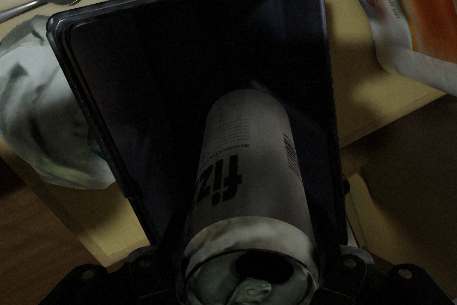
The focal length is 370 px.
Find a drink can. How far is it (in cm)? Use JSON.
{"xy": [238, 243], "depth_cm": 13.2}
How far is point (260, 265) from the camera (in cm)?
13.9
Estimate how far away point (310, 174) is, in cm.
33.9
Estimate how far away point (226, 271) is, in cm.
14.1
